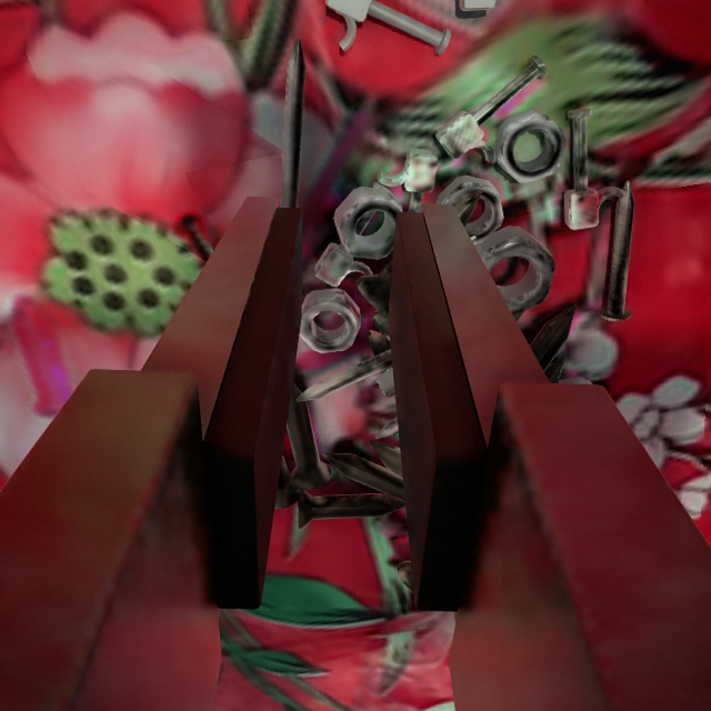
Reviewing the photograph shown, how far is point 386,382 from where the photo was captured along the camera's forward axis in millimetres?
114

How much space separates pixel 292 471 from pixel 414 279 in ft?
0.25

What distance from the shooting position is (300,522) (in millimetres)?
131

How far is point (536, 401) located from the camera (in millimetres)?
37

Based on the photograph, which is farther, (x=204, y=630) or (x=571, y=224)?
(x=571, y=224)

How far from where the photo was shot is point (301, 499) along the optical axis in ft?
0.43

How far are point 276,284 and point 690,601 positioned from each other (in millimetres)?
44

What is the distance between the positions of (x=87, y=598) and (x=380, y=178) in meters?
0.09

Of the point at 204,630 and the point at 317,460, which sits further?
the point at 317,460

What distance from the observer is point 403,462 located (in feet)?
0.20

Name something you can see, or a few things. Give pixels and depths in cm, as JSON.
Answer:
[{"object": "nail", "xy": [286, 199], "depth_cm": 10.3}, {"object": "nut", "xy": [349, 216], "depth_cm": 9.9}, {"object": "small metal fastener", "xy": [460, 137], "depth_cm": 9.7}]

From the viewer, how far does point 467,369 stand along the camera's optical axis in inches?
1.94

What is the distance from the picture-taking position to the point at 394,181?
102 mm

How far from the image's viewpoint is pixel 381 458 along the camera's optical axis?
0.13m

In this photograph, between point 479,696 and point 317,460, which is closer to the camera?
point 479,696

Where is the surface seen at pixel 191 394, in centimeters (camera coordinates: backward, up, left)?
(-3.7, -0.2, 0.9)

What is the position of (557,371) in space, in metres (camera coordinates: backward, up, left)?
(-0.119, -0.003, -0.035)

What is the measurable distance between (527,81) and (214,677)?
0.279 feet
